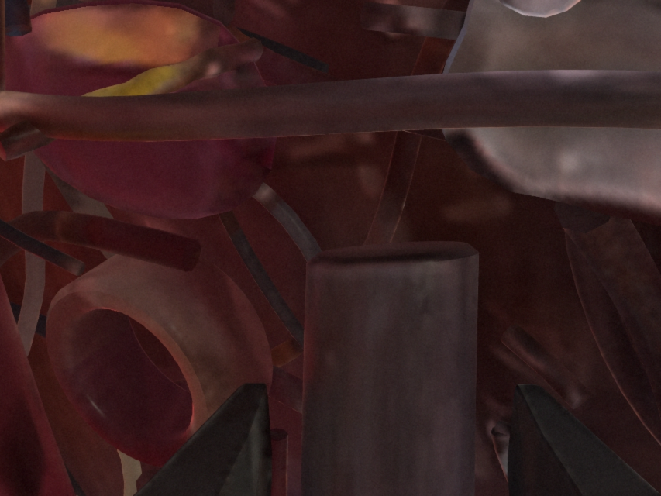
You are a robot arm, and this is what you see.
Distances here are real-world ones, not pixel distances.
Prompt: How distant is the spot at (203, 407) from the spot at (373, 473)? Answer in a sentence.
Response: A string stretched from the spot at (373, 473) to the spot at (203, 407) would measure 3.8 cm.

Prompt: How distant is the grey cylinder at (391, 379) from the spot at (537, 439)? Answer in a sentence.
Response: A string stretched from the spot at (537, 439) to the grey cylinder at (391, 379) would measure 1.7 cm.

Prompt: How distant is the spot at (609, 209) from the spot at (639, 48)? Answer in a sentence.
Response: A string stretched from the spot at (639, 48) to the spot at (609, 209) would measure 1.4 cm.

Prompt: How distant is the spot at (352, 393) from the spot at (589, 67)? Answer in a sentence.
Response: A string stretched from the spot at (589, 67) to the spot at (352, 393) would measure 4.4 cm.

